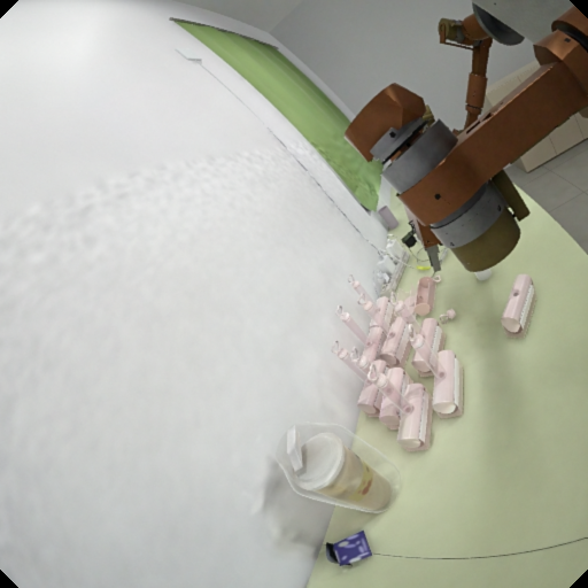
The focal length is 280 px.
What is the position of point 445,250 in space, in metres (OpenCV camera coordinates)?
(0.470, -0.134, 0.768)

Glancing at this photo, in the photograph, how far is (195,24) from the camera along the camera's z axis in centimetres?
88.9

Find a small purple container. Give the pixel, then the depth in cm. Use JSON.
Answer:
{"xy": [338, 555], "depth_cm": 30.6}

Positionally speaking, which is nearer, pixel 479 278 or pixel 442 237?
pixel 442 237

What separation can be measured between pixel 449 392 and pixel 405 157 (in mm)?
393

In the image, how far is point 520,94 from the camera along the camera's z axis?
0.301ft

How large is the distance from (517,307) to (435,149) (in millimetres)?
414

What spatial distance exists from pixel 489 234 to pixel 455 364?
376 mm

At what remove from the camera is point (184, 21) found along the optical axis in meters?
0.81

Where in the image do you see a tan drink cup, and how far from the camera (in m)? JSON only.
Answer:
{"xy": [342, 464], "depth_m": 0.301}

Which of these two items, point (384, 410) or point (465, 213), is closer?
point (465, 213)

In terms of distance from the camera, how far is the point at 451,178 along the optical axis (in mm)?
142

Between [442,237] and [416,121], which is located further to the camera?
[442,237]

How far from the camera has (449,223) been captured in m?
0.16

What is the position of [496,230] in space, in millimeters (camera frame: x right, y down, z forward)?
(138, -43, 150)

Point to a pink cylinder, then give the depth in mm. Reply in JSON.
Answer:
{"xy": [414, 432], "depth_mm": 384}

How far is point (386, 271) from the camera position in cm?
88.0

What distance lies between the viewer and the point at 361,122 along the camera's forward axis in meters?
0.15

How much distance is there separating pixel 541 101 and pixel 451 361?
44.4 cm

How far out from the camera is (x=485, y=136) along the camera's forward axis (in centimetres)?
12.1
